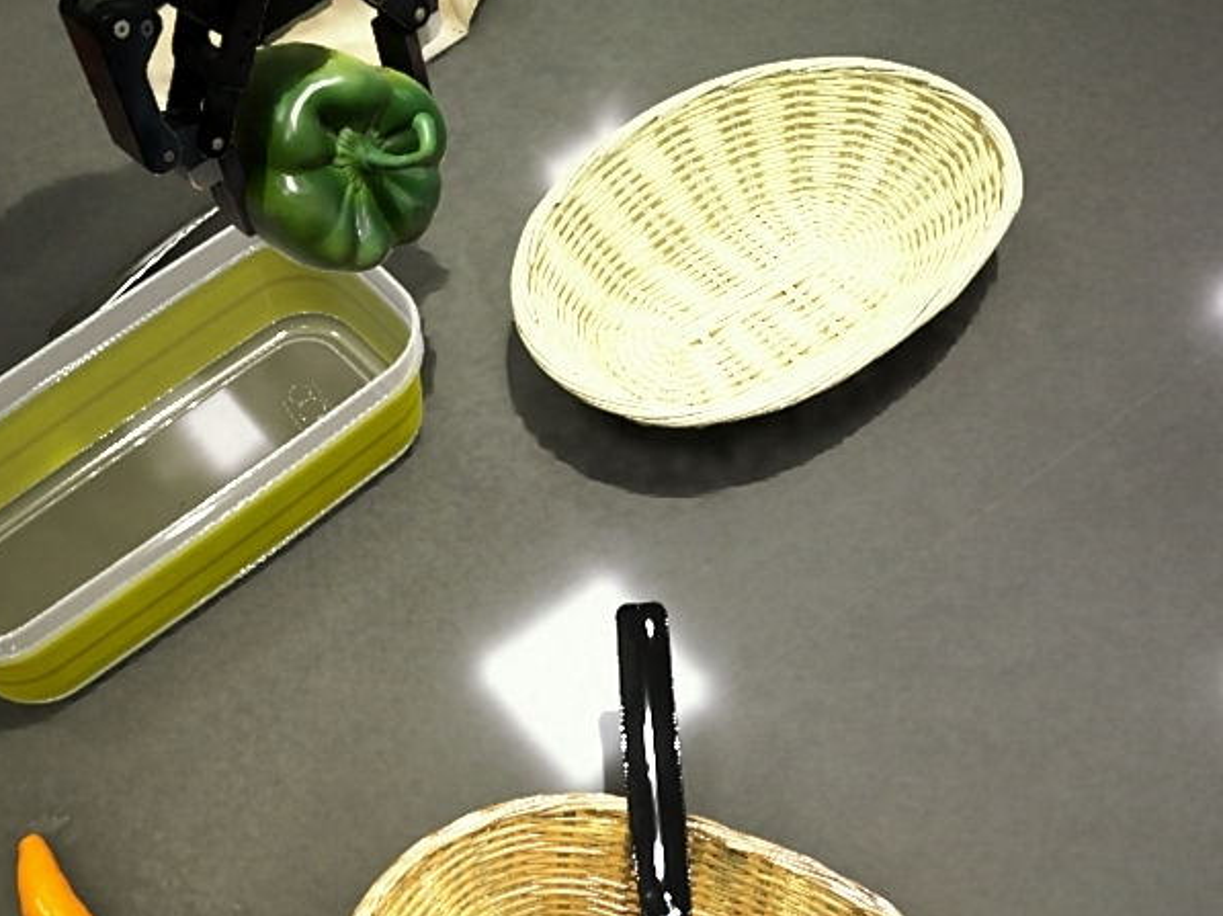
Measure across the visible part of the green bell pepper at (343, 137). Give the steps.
Real size ≈ 7.3 cm
Opposite edges: (301, 264), (368, 63)
Size in pixels = √((368 - 301)² + (264 - 63)²) = 212 px
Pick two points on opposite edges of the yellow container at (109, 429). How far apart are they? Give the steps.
Real size ≈ 12.5 cm
Opposite edges: (71, 330), (240, 575)
Size in pixels = √((240 - 71)² + (575 - 330)²) = 298 px
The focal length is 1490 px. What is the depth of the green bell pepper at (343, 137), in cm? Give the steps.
Depth = focal length × real size / size in pixels = 1490 × 7.3 / 212 = 51.3 cm
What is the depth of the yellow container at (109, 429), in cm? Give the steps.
Depth = focal length × real size / size in pixels = 1490 × 12.5 / 298 = 62.5 cm
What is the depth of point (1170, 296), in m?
0.648
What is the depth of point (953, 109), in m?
0.657
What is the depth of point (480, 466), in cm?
64.7
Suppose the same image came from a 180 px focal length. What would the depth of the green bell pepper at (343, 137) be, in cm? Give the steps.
Depth = focal length × real size / size in pixels = 180 × 7.3 / 212 = 6.2 cm
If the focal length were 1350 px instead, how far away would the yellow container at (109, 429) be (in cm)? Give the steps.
Depth = focal length × real size / size in pixels = 1350 × 12.5 / 298 = 56.6 cm
